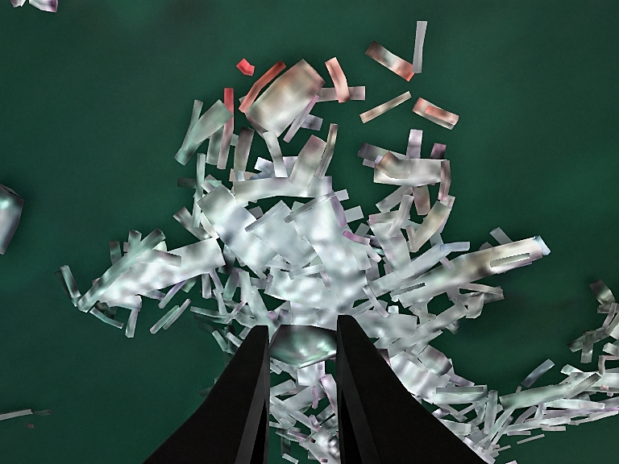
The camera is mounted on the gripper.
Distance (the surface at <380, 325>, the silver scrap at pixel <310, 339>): 3.1 cm
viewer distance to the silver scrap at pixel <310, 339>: 11.3 cm
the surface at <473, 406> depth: 15.0 cm
